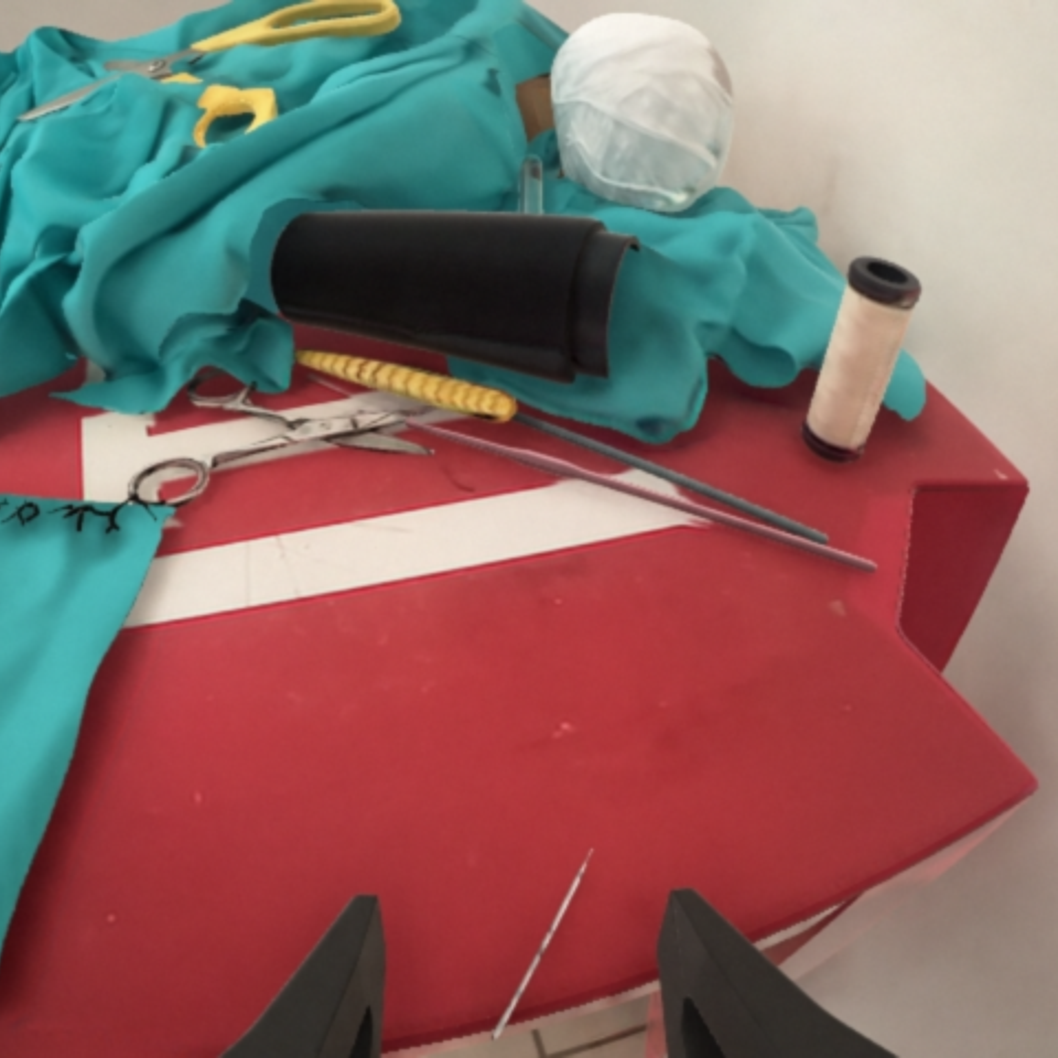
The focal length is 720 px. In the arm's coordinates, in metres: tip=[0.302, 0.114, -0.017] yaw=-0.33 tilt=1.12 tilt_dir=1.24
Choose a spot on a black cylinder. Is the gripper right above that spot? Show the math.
Black cylinder: pixel (446, 292)
Where the gripper would land: (516, 954)
Gap right in the image ≈ -0.015 m
Gap up in the image ≈ 0.150 m
Image right, in the arm's axes = (cos(yaw), sin(yaw)) = (cos(-0.33), sin(-0.33)) = (0.946, -0.324)
Image up, in the arm's axes = (-sin(yaw), cos(yaw)) = (0.324, 0.946)
Move = gap right × image right + gap up × image up = -0.015 × (0.946, -0.324) + 0.150 × (0.324, 0.946) = (0.034, 0.147) m
New position = tip + move = (0.302, 0.114) + (0.034, 0.147) = (0.336, 0.261) m
Distance to move = √(0.034² + 0.147²) = 0.151 m
Lined up (within 0.02 m)? 0.151 ≥ 0.02, so no
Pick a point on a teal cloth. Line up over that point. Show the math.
Teal cloth: pixel (241, 333)
Where the gripper would land: (516, 954)
Gap right in the image ≈ -0.081 m
Gap up in the image ≈ 0.173 m
Image right, in the arm's axes = (cos(yaw), sin(yaw)) = (cos(-0.33), sin(-0.33)) = (0.946, -0.324)
Image up, in the arm's axes = (-sin(yaw), cos(yaw)) = (0.324, 0.946)
Move = gap right × image right + gap up × image up = -0.081 × (0.946, -0.324) + 0.173 × (0.324, 0.946) = (-0.021, 0.190) m
New position = tip + move = (0.302, 0.114) + (-0.021, 0.190) = (0.281, 0.304) m
Distance to move = √((-0.021)² + 0.190²) = 0.191 m
Already lined up (within 0.02 m)? 0.191 ≥ 0.02, so no
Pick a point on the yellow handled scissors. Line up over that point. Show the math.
Yellow handled scissors: pixel (230, 40)
Where the gripper would land: (516, 954)
Gap right in the image ≈ -0.120 m
Gap up in the image ≈ 0.323 m
Image right, in the arm's axes = (cos(yaw), sin(yaw)) = (cos(-0.33), sin(-0.33)) = (0.946, -0.324)
Image up, in the arm's axes = (-sin(yaw), cos(yaw)) = (0.324, 0.946)
Move = gap right × image right + gap up × image up = -0.120 × (0.946, -0.324) + 0.323 × (0.324, 0.946) = (-0.009, 0.344) m
New position = tip + move = (0.302, 0.114) + (-0.009, 0.344) = (0.293, 0.458) m
Distance to move = √((-0.009)² + 0.344²) = 0.344 m
Already lined up (within 0.02 m)? 0.344 ≥ 0.02, so no
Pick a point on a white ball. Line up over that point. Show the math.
White ball: pixel (655, 104)
Where the gripper would land: (516, 954)
Gap right in the image ≈ 0.063 m
Gap up in the image ≈ 0.266 m
Image right, in the arm's axes = (cos(yaw), sin(yaw)) = (cos(-0.33), sin(-0.33)) = (0.946, -0.324)
Image up, in the arm's axes = (-sin(yaw), cos(yaw)) = (0.324, 0.946)
Move = gap right × image right + gap up × image up = 0.063 × (0.946, -0.324) + 0.266 × (0.324, 0.946) = (0.146, 0.231) m
New position = tip + move = (0.302, 0.114) + (0.146, 0.231) = (0.448, 0.345) m
Distance to move = √(0.146² + 0.231²) = 0.273 m
Already lined up (within 0.02 m)? 0.273 ≥ 0.02, so no
